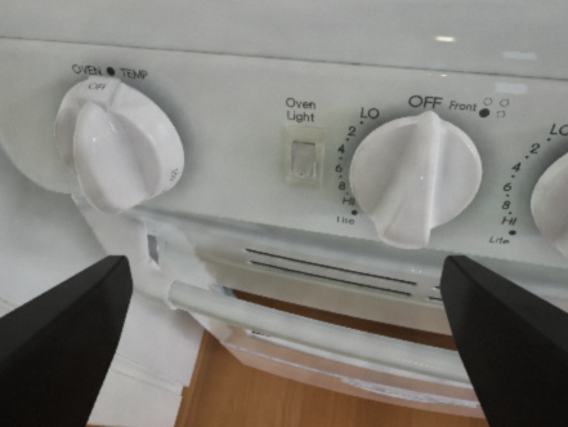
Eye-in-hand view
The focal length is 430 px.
The camera sees the small light switch at (308, 150) at a depth of 18.8cm.
The oven knob at (143, 165) lies at roughly 19.1cm from the camera.
The real-world distance between the small light switch at (308, 150) and the stove knob at (388, 170) is approximately 3.7cm.
The camera is separated from the stove knob at (388, 170) by 17.0cm.
